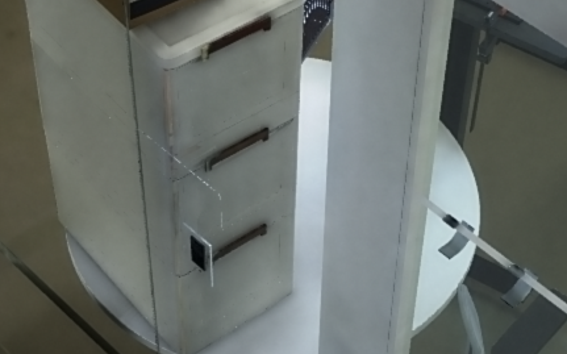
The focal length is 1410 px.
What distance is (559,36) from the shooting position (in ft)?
5.270

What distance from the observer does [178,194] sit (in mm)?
2483

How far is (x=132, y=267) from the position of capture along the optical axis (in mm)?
2839

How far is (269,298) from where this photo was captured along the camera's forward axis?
2916 mm

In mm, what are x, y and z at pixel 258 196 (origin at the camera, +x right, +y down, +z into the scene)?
(-47, 37, 2653)

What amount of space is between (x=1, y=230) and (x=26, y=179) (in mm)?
197

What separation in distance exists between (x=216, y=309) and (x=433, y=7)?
3.938 ft

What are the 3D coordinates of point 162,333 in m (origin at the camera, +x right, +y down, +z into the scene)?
(-0.243, 0.315, 2.877)

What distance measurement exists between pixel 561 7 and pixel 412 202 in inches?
20.71

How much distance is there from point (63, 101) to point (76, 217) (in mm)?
355

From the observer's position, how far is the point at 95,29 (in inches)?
94.88

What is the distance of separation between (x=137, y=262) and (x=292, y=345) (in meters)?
0.360

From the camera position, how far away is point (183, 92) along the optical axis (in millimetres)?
2315

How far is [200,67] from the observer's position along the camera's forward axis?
7.554 ft

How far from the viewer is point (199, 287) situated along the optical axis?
271.5cm

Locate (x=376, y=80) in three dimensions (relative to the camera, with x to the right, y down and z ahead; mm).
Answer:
(128, -131, 1929)

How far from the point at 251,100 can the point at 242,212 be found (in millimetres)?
284

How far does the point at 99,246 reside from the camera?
2948mm
